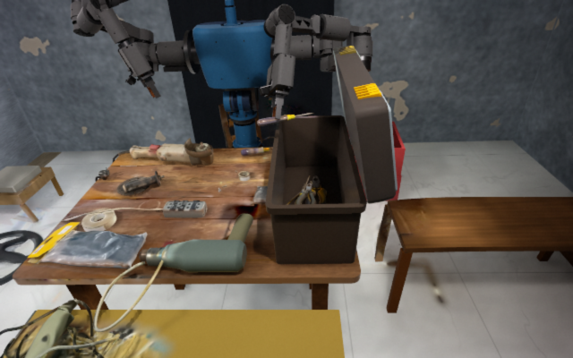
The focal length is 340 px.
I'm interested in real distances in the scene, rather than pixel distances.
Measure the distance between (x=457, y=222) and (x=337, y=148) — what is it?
68.6 cm

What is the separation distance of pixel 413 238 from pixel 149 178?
1043mm

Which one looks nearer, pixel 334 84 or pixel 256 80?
pixel 256 80

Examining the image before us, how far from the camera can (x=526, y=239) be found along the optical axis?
4.406 feet

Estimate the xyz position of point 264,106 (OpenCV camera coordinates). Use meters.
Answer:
(-0.176, -0.579, 2.701)

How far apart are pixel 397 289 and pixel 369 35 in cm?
104.9

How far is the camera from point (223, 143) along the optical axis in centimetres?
287.1

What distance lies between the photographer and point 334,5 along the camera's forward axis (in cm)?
237.0

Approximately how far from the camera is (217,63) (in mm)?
1322

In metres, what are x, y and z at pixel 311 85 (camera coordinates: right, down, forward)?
(0.190, -0.721, 2.590)

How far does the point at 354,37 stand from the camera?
111.2cm

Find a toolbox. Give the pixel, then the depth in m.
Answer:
(329,140), 1.166 m

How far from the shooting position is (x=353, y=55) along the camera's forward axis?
888mm

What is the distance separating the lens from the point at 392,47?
2513 millimetres

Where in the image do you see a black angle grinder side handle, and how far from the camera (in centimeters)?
[144, 183], 113.1 centimeters

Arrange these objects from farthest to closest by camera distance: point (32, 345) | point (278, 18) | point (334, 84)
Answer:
point (334, 84)
point (278, 18)
point (32, 345)

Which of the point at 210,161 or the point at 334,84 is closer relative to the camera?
the point at 210,161

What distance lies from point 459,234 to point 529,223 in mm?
316

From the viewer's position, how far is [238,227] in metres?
0.905
